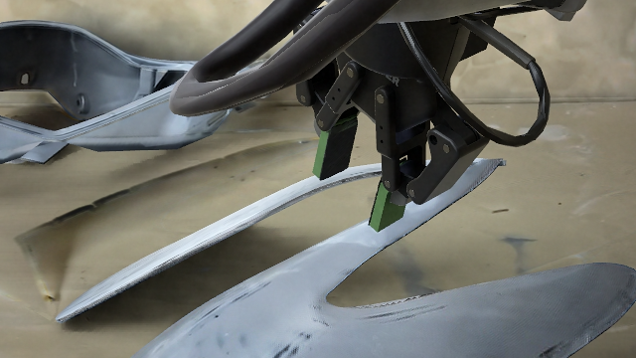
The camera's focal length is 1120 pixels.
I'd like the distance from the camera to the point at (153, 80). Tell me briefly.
Estimated at 1.109 m.
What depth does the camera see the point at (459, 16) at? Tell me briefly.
Around 0.555 m.
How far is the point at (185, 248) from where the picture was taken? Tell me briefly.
Its depth is about 0.833 m.
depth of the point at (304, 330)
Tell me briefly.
Maybe 0.706 m.
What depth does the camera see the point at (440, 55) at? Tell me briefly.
0.587 m from the camera.
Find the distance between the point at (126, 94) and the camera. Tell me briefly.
Approximately 1.123 m.
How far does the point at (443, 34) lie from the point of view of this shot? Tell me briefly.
About 0.576 m.
